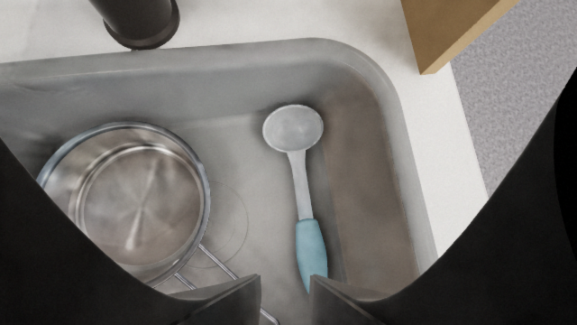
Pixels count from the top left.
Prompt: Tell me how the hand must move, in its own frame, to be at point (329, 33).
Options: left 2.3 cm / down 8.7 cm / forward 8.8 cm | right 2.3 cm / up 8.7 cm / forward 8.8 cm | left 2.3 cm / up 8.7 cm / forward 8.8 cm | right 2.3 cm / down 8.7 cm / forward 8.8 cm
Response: right 2.3 cm / up 8.7 cm / forward 8.8 cm

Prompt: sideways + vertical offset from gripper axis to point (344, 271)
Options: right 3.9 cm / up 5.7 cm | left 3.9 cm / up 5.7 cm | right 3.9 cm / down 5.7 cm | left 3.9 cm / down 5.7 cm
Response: right 3.9 cm / down 5.7 cm

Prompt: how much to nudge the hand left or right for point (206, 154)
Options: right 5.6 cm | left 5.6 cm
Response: left 5.6 cm

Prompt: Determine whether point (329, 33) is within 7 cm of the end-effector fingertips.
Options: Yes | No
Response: No

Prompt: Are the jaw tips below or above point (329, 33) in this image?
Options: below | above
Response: below

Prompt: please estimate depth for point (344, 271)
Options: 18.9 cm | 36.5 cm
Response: 18.9 cm

